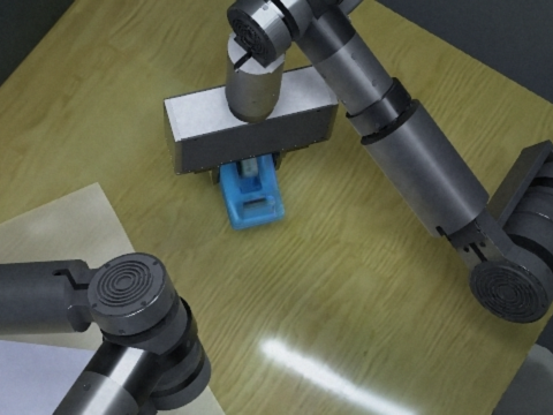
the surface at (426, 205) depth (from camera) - 3.9 feet
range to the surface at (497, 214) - 4.0 feet
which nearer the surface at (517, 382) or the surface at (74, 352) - The surface at (74, 352)
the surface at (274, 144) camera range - 4.3 feet
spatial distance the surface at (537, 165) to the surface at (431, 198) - 0.5 feet
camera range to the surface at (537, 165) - 4.2 feet
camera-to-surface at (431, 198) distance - 3.9 feet
